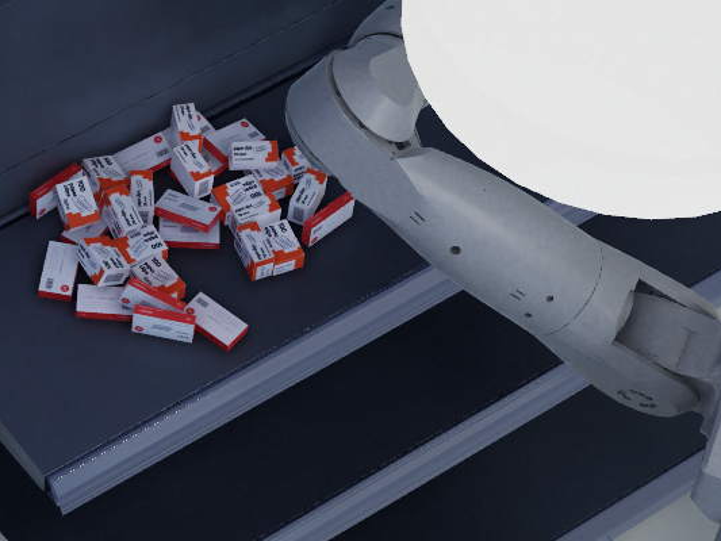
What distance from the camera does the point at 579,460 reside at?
4.77 m

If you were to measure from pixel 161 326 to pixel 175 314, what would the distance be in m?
0.02

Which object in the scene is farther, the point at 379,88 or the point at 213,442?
the point at 213,442

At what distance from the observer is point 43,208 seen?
392.2 cm

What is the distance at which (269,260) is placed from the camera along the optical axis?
12.764 ft

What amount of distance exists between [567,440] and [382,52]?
147.7 centimetres

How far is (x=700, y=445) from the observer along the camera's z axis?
4809 millimetres

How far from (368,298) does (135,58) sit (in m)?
0.37

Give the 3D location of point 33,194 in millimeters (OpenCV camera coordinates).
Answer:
(-362, -85, 3902)

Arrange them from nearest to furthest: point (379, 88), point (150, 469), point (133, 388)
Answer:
point (379, 88), point (133, 388), point (150, 469)

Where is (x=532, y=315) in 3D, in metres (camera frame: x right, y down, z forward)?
(0.169, 0.045, 3.468)

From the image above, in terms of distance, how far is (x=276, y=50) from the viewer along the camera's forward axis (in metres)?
4.04

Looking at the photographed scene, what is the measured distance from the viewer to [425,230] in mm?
3396

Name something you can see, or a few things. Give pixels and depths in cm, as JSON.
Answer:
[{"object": "paper clip box", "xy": [92, 253], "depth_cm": 386.1}]

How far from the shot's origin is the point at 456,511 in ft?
15.45

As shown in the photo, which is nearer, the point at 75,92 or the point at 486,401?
the point at 75,92

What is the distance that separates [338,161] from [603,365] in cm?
35.9

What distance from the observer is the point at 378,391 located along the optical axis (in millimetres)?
4359
